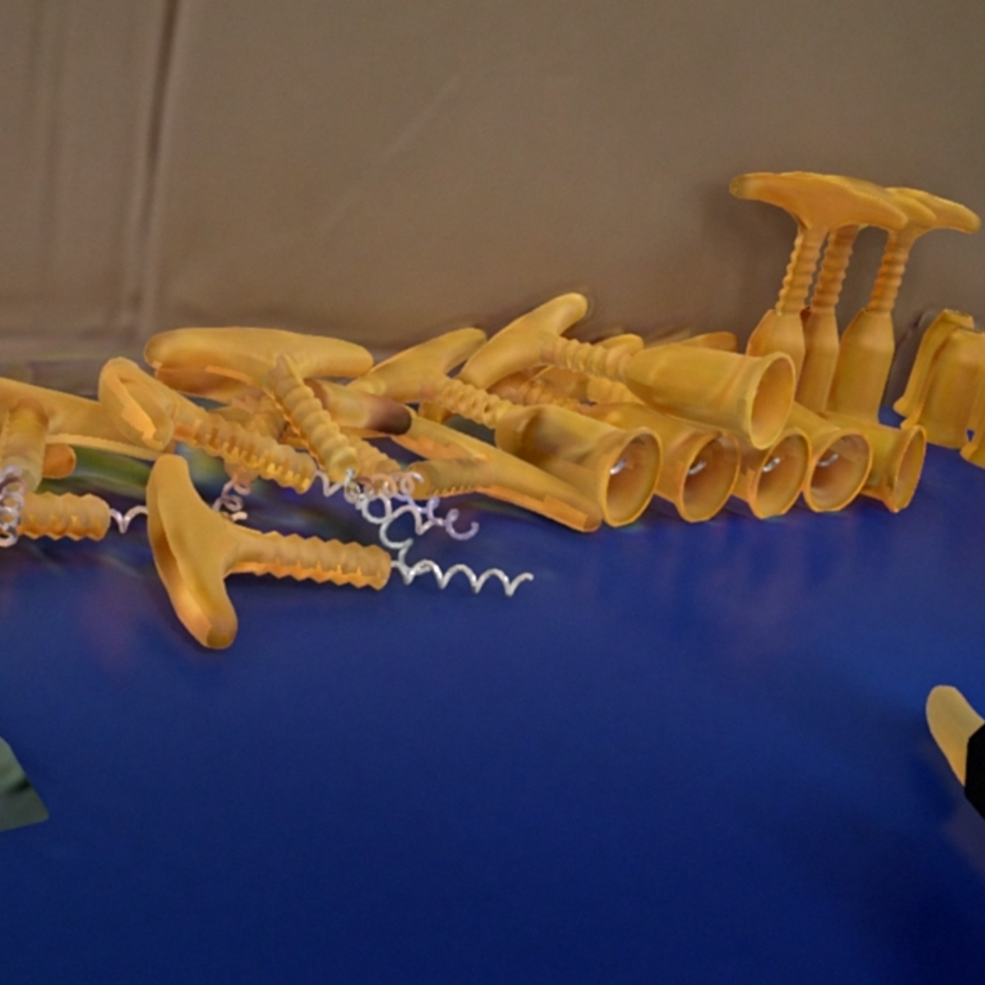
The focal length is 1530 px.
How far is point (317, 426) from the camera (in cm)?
45.0
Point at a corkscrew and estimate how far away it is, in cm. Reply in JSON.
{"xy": [147, 409], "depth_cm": 38.6}
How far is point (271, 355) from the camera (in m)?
0.47
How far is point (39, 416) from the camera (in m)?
0.42
